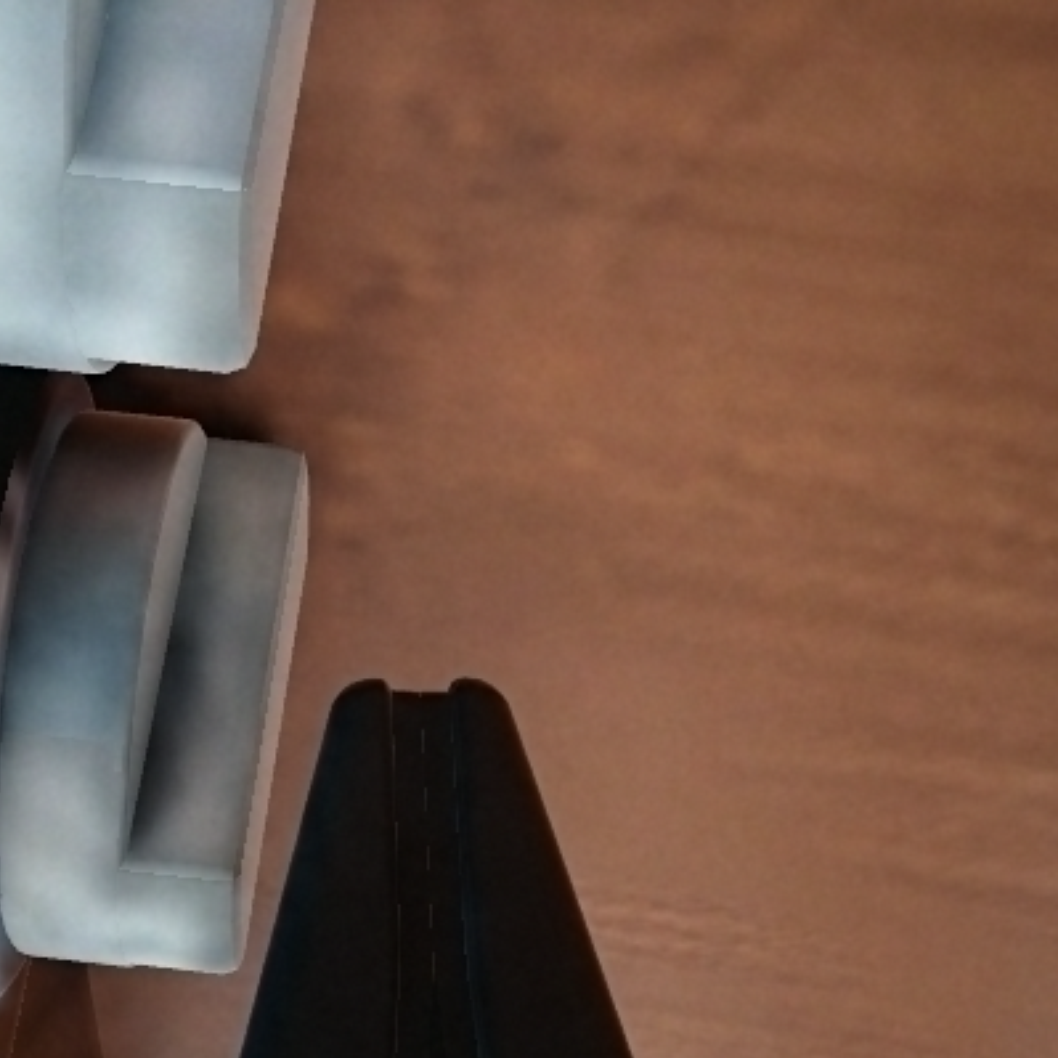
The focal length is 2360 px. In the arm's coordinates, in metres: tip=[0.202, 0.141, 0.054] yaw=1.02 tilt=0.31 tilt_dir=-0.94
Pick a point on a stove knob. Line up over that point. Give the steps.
Stove knob: pixel (176, 751)
Where the gripper would land: (499, 124)
Offset right in the picture ≈ -0.012 m
Offset up in the picture ≈ -0.020 m
Picture right, in the arm's axes = (cos(yaw), sin(yaw)) = (cos(1.02), sin(1.02)) = (0.523, 0.852)
Picture up, in the arm's axes = (-sin(yaw), cos(yaw)) = (-0.852, 0.523)
Move = offset right * picture right + offset up * picture up = -0.012 * (0.523, 0.852) + (-0.020) * (-0.852, 0.523) = (0.011, -0.021) m
New position = tip + move = (0.202, 0.141) + (0.011, -0.021) = (0.213, 0.120) m
Distance to move = sqrt(0.011^2 + (-0.021)^2) = 0.024 m
Lined up before moving (within 0.02 m)? 0.024 >= 0.02, so no
